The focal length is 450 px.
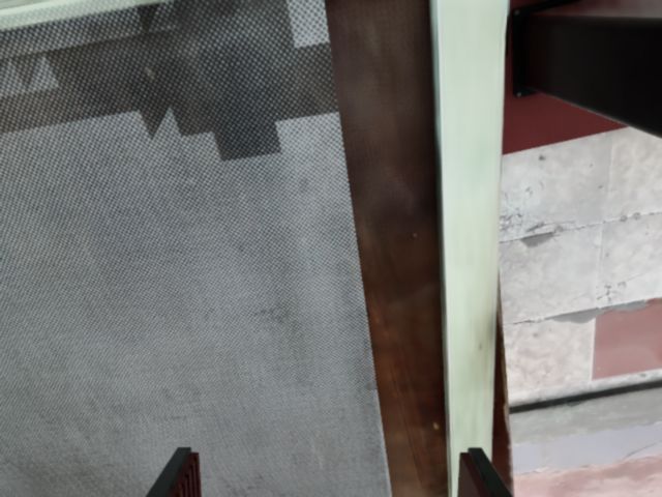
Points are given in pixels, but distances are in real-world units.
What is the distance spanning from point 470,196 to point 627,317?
4.734 ft

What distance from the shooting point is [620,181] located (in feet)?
4.015

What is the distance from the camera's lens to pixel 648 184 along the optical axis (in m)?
1.229

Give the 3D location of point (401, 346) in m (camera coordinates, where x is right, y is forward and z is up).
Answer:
(0.064, 0.405, -0.089)

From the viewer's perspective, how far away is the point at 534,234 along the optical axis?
4.251ft

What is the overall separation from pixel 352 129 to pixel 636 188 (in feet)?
4.084

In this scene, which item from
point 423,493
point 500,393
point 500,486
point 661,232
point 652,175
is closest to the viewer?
point 500,486

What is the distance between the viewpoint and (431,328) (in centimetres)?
39.6

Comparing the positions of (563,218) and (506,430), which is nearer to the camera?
(506,430)

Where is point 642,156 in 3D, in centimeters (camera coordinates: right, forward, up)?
(83.3, 119.1, 24.4)

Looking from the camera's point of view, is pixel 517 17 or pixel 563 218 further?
pixel 563 218

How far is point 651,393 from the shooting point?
61.10 inches

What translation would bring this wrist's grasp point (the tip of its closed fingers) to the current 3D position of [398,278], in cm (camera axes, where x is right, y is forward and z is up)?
(5.7, 20.6, 5.1)

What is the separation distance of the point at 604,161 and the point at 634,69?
0.618m

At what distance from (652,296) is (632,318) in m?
0.091

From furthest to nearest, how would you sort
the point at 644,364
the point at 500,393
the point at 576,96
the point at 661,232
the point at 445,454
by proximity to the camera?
the point at 644,364 > the point at 661,232 > the point at 576,96 > the point at 445,454 > the point at 500,393

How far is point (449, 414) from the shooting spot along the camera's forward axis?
42.1cm

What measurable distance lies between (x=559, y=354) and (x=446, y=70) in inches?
58.68

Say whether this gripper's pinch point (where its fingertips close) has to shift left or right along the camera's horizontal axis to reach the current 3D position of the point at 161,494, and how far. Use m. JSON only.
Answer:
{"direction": "left", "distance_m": 0.048}

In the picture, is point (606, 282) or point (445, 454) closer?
point (445, 454)

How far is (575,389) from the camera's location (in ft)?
5.183

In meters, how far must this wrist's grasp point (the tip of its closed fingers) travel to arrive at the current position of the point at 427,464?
0.372

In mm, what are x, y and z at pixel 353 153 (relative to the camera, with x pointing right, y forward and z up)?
(16, 319, 68)

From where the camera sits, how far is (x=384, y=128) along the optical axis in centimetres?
31.1

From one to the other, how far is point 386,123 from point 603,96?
619 mm

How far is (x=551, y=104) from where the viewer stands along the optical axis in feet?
3.567

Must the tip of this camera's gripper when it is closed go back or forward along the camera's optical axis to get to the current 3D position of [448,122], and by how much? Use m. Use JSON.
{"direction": "forward", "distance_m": 0.126}
